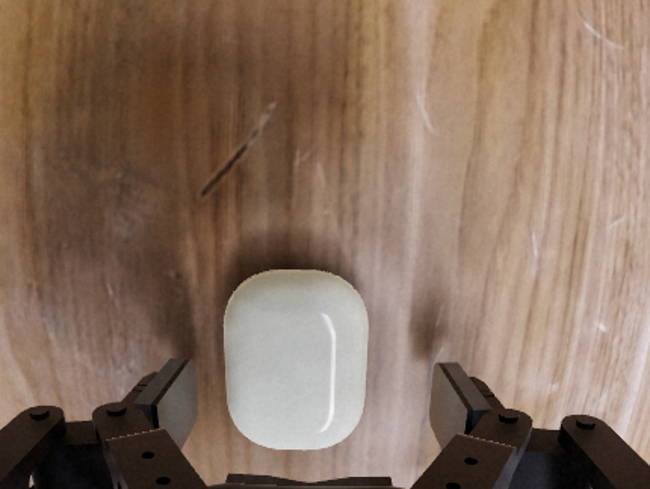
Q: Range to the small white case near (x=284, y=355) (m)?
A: 0.141 meters
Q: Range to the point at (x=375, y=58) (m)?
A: 0.151 meters
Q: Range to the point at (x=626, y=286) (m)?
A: 0.165 meters
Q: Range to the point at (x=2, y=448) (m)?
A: 0.079 meters
